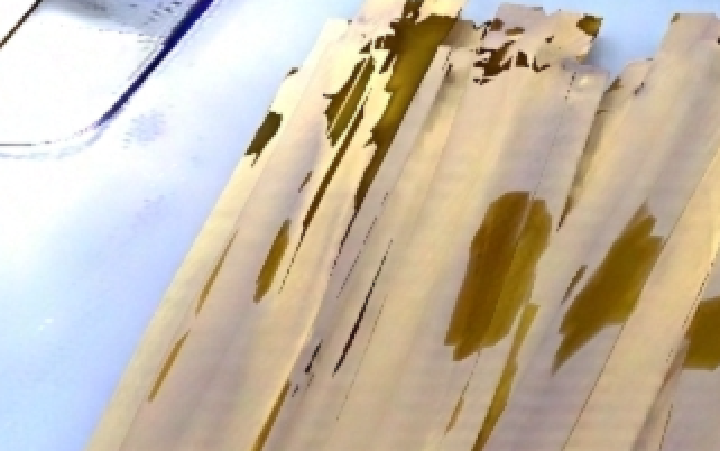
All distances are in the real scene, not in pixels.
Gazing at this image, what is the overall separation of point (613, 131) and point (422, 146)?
0.145 ft

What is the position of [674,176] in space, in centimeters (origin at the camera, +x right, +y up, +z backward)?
(7.0, 1.1, -80.9)

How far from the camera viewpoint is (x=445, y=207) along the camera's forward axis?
80.6 centimetres

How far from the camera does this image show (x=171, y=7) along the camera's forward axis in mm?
919

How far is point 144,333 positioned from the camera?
0.771m

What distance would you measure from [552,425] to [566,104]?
0.475ft

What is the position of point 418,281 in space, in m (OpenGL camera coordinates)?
(0.012, -0.012, -0.777)

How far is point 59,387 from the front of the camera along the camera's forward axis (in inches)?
29.82

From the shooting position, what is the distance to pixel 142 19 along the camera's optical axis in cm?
91.4

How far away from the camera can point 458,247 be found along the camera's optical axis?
786 millimetres

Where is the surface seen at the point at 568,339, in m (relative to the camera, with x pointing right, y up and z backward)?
(0.043, -0.024, -0.748)

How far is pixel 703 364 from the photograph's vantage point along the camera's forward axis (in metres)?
0.735

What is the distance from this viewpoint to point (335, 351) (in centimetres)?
75.6

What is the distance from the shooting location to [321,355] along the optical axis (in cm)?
75.4
